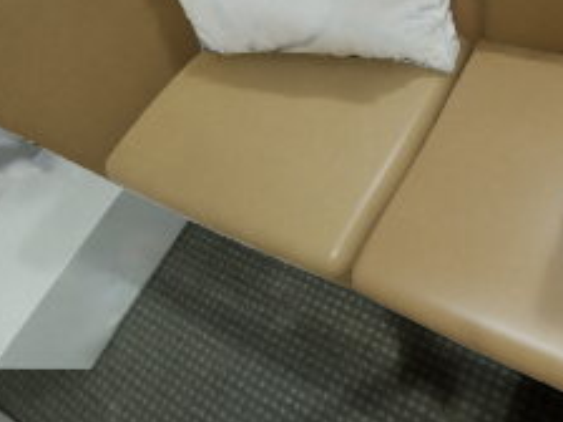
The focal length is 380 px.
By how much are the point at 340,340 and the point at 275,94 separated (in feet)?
1.997

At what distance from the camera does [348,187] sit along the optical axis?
0.572 meters

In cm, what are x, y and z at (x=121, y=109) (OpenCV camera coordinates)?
(-26.5, -19.9, 90.9)

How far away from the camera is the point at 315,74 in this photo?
0.711m

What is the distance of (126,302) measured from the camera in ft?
4.395

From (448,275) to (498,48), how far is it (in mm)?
424

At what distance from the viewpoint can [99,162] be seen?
0.918 m

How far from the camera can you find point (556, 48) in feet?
1.659

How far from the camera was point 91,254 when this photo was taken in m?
1.218

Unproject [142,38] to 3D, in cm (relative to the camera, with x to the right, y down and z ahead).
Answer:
(-22.7, -33.4, 88.6)

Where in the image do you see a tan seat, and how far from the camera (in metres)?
(312,192), 0.596 metres

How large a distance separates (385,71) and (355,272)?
360mm

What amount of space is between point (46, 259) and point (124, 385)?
0.379 m

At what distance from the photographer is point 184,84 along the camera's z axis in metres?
0.872

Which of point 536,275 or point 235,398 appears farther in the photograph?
point 235,398

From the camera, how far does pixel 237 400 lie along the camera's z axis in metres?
1.058
